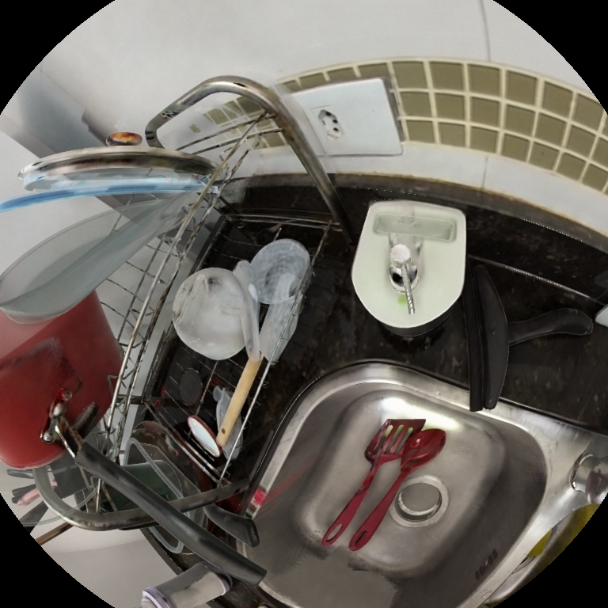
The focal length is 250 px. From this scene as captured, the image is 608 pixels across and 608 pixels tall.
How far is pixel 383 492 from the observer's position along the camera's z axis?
13.90 inches

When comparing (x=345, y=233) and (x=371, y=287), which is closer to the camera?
(x=371, y=287)

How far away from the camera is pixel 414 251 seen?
203 mm

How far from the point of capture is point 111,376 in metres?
0.146

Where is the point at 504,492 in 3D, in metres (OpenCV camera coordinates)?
(0.315, 0.297, 0.212)

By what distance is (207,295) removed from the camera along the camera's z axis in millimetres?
281

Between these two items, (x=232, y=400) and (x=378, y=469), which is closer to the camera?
(x=232, y=400)

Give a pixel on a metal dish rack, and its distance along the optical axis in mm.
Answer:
(277,108), 147 mm

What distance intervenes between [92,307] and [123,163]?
0.113 meters

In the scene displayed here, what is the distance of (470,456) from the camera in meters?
0.304

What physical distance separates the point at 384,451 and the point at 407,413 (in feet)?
0.262

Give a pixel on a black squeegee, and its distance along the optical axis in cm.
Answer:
(483,394), 19.0 cm

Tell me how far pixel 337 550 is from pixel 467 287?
0.534m

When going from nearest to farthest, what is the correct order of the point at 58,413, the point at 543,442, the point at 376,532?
the point at 58,413 < the point at 543,442 < the point at 376,532

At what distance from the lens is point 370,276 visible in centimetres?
21.4

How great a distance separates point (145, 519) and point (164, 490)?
0.653 ft

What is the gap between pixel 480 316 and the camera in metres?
0.212

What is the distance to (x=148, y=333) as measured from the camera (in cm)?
18.1

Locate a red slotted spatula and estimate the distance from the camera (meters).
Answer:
[346, 522], 0.317 meters

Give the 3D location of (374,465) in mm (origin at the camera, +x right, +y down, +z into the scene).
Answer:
(128, 293, 368)
